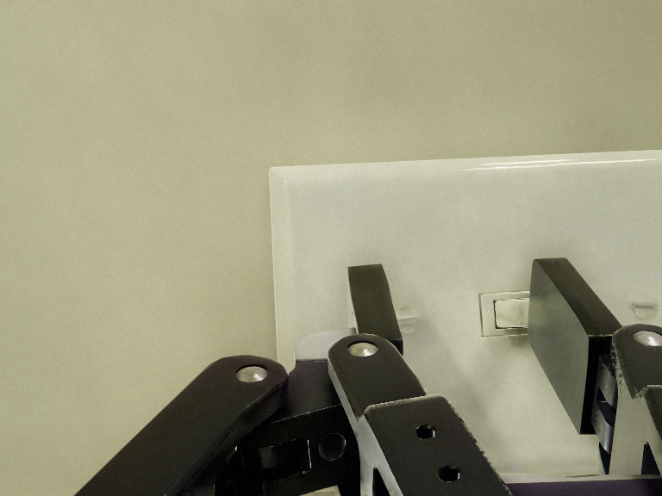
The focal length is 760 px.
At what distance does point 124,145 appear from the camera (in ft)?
0.641

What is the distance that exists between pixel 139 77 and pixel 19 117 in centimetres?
3.2

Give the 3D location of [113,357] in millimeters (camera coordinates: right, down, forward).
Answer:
(-54, 27, 189)

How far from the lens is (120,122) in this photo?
0.196 m

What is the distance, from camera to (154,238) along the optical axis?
193mm

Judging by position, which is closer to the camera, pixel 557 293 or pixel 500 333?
pixel 557 293

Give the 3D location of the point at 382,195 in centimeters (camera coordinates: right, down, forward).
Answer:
(1.3, -1.3, 19.1)

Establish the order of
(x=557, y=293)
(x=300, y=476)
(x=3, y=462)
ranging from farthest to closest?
1. (x=3, y=462)
2. (x=557, y=293)
3. (x=300, y=476)

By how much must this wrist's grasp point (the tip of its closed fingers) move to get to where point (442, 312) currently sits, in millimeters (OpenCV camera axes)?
(0, 4, 17)

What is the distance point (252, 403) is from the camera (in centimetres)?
11.2

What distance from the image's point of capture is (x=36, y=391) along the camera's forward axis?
18.8 centimetres

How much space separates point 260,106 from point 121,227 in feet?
0.155

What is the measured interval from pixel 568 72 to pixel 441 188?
0.159ft

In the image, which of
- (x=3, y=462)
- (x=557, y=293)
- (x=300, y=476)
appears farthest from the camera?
(x=3, y=462)

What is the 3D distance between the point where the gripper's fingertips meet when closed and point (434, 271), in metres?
0.019

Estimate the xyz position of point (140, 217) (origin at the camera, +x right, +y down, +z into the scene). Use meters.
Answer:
(-0.049, -0.008, 0.194)

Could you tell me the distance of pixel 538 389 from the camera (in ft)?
0.613

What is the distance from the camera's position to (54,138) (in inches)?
7.67

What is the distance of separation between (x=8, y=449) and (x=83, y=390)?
0.074ft

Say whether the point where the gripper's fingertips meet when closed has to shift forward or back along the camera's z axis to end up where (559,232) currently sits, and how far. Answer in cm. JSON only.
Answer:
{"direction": "forward", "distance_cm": 1.9}

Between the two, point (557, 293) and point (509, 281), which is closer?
point (557, 293)

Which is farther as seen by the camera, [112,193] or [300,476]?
[112,193]

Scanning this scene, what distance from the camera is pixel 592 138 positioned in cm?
20.1

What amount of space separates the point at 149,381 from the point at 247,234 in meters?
0.044

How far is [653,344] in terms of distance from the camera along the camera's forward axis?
4.90 inches

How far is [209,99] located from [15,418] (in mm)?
93

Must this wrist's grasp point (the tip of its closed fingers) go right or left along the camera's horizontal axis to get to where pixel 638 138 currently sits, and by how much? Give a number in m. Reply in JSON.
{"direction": "right", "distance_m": 0.053}
